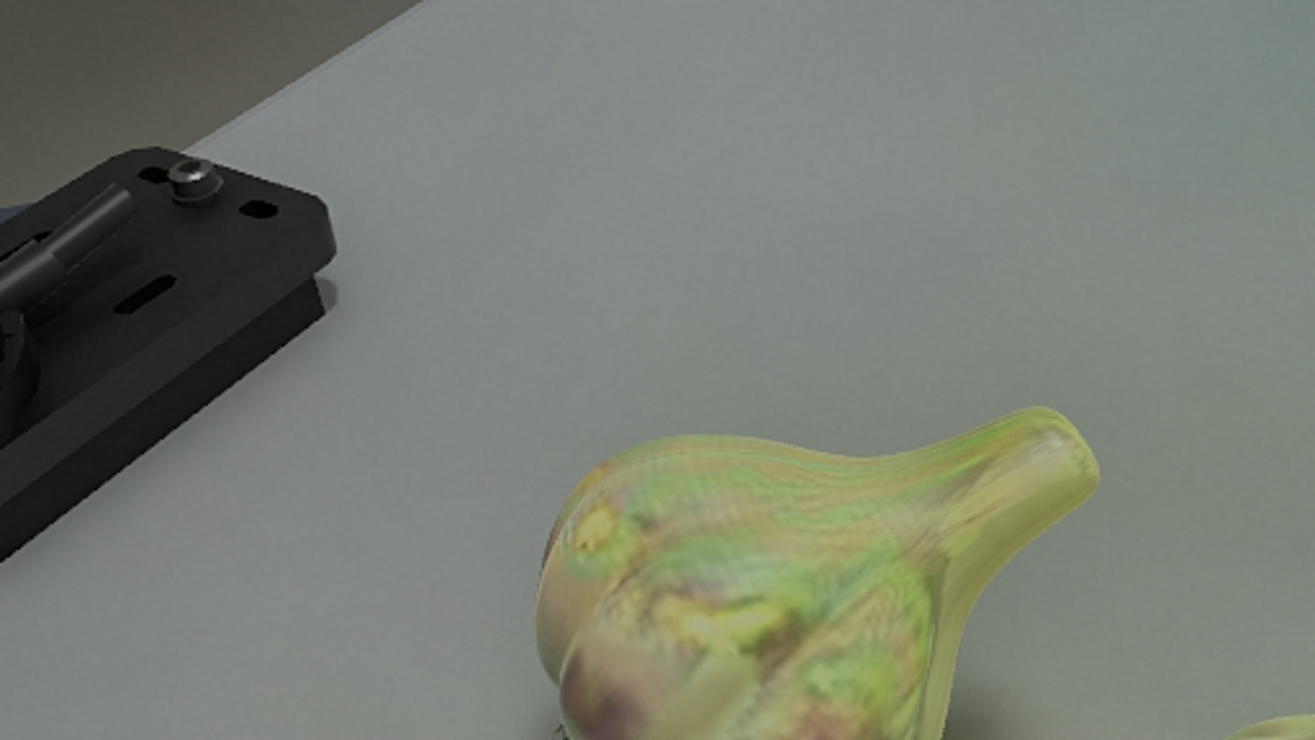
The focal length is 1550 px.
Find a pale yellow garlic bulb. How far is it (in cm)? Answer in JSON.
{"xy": [833, 594], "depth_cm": 19.5}
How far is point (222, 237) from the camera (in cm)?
33.6
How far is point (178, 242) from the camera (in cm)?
33.6
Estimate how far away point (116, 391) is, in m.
0.303
